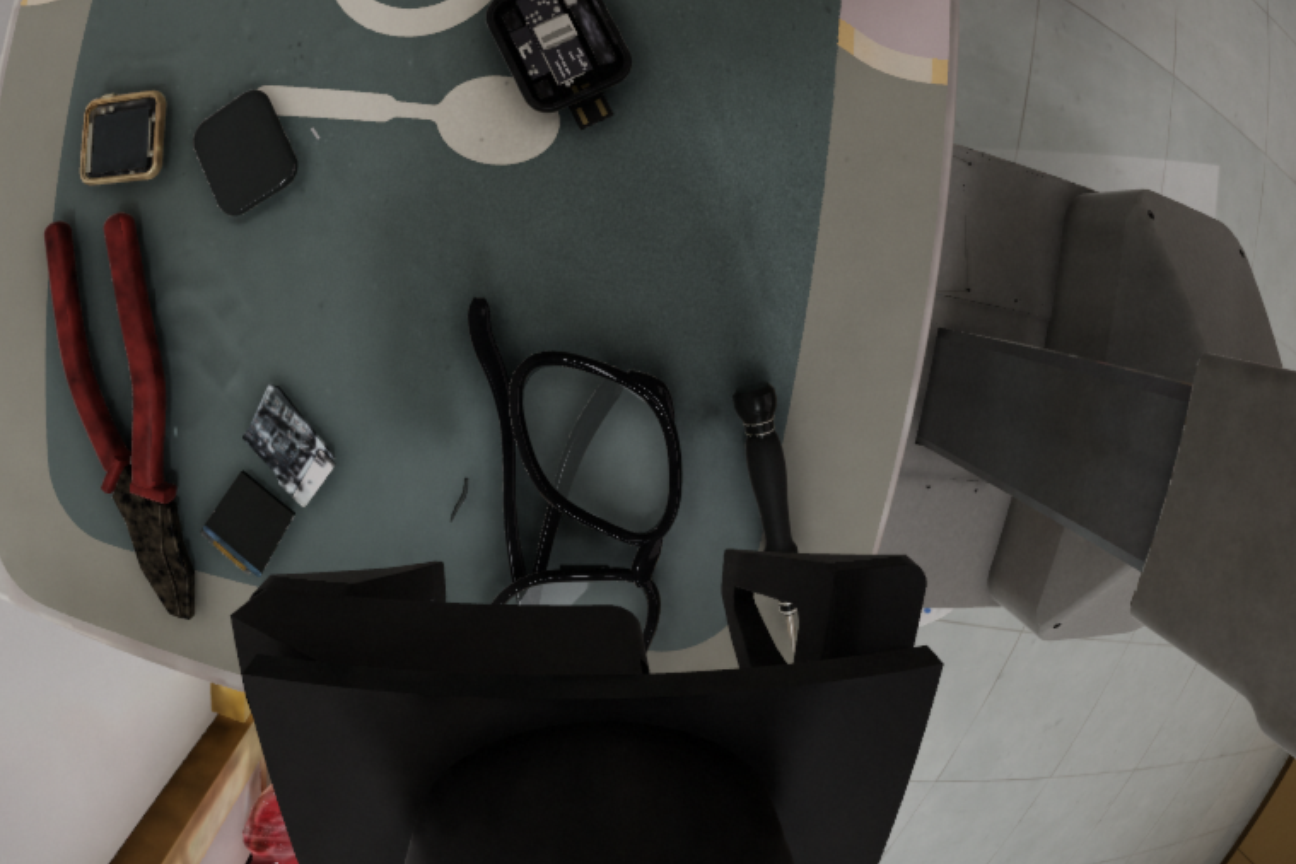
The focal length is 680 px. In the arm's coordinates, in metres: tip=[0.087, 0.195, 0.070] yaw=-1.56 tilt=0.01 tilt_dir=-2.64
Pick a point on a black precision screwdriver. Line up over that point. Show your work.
Black precision screwdriver: pixel (770, 492)
Where the gripper would land: (581, 517)
Gap right in the picture ≈ 0.067 m
Gap up in the picture ≈ 0.009 m
Picture right, in the arm's axes = (cos(yaw), sin(yaw)) = (cos(-1.56), sin(-1.56)) = (0.011, -1.000)
Picture up, in the arm's axes = (-sin(yaw), cos(yaw)) = (1.000, 0.011)
Move = gap right · picture right + gap up · picture up = 0.067 · (0.011, -1.000) + 0.009 · (1.000, 0.011) = (0.010, -0.067) m
New position = tip + move = (0.087, 0.195) + (0.010, -0.067) = (0.097, 0.128) m
Distance to move = √(0.010² + (-0.067)²) = 0.068 m
Lined up before moving (within 0.02 m)? 0.068 ≥ 0.02, so no
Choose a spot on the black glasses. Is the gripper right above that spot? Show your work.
Black glasses: pixel (576, 453)
Where the gripper would land: (581, 517)
Gap right in the picture ≈ -0.002 m
Gap up in the picture ≈ 0.023 m
Picture right, in the arm's axes = (cos(yaw), sin(yaw)) = (cos(-1.56), sin(-1.56)) = (0.011, -1.000)
Picture up, in the arm's axes = (-sin(yaw), cos(yaw)) = (1.000, 0.011)
Move = gap right · picture right + gap up · picture up = -0.002 · (0.011, -1.000) + 0.023 · (1.000, 0.011) = (0.023, 0.002) m
New position = tip + move = (0.087, 0.195) + (0.023, 0.002) = (0.110, 0.197) m
Distance to move = √(0.023² + 0.002²) = 0.023 m
Lined up (within 0.02 m)? 0.023 ≥ 0.02, so no
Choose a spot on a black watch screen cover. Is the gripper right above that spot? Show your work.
Black watch screen cover: pixel (253, 137)
Where the gripper would land: (581, 517)
Gap right in the picture ≈ -0.121 m
Gap up in the picture ≈ 0.137 m
Picture right, in the arm's axes = (cos(yaw), sin(yaw)) = (cos(-1.56), sin(-1.56)) = (0.011, -1.000)
Picture up, in the arm's axes = (-sin(yaw), cos(yaw)) = (1.000, 0.011)
Move = gap right · picture right + gap up · picture up = -0.121 · (0.011, -1.000) + 0.137 · (1.000, 0.011) = (0.136, 0.123) m
New position = tip + move = (0.087, 0.195) + (0.136, 0.123) = (0.223, 0.318) m
Distance to move = √(0.136² + 0.123²) = 0.183 m
Lined up (within 0.02 m)? 0.183 ≥ 0.02, so no
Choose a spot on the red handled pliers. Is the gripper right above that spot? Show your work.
Red handled pliers: pixel (142, 477)
Where the gripper would land: (581, 517)
Gap right in the picture ≈ -0.174 m
Gap up in the picture ≈ 0.008 m
Picture right, in the arm's axes = (cos(yaw), sin(yaw)) = (cos(-1.56), sin(-1.56)) = (0.011, -1.000)
Picture up, in the arm's axes = (-sin(yaw), cos(yaw)) = (1.000, 0.011)
Move = gap right · picture right + gap up · picture up = -0.174 · (0.011, -1.000) + 0.008 · (1.000, 0.011) = (0.006, 0.174) m
New position = tip + move = (0.087, 0.195) + (0.006, 0.174) = (0.093, 0.369) m
Distance to move = √(0.006² + 0.174²) = 0.174 m
Lined up (within 0.02 m)? 0.174 ≥ 0.02, so no
